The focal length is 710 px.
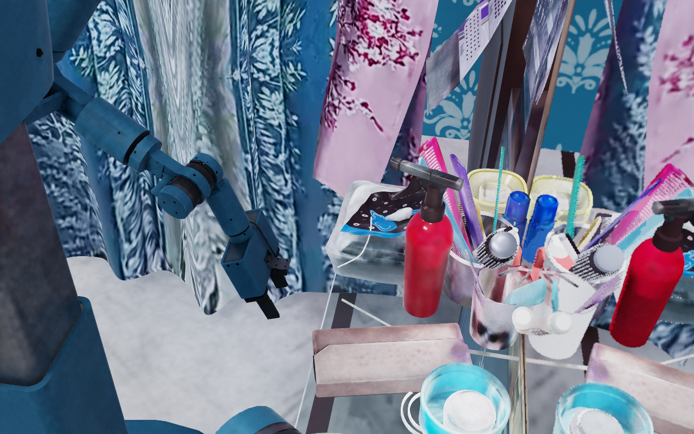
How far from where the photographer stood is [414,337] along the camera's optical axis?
2.850 ft

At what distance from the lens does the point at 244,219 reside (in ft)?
3.953

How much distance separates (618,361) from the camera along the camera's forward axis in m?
0.474

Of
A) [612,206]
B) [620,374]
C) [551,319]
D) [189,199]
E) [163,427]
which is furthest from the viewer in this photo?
[163,427]

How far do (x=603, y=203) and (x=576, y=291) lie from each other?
97 mm

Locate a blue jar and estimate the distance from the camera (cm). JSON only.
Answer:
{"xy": [447, 410], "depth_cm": 76.5}

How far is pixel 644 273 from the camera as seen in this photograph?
442mm

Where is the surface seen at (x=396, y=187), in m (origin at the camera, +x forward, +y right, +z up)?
(1.066, 0.073, 0.043)

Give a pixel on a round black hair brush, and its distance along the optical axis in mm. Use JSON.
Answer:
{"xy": [490, 251], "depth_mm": 777}

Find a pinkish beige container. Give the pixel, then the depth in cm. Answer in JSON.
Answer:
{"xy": [407, 350], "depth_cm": 84.2}

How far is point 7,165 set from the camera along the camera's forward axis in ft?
2.191

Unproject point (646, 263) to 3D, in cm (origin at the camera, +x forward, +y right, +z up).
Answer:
(44.2, 18.5, -2.9)

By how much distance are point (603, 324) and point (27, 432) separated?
642mm

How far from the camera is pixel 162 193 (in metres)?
1.089

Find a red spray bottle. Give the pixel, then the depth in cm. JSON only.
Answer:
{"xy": [419, 250], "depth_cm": 84.6}

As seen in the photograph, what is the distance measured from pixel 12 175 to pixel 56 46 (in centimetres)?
37.6

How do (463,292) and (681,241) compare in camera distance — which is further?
(463,292)

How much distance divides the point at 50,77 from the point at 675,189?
0.544m

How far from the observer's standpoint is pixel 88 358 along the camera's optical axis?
866mm

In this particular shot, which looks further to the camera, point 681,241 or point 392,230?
point 392,230

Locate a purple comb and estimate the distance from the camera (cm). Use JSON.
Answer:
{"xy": [472, 214], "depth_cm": 90.4}

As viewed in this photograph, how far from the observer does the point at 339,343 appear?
858 mm
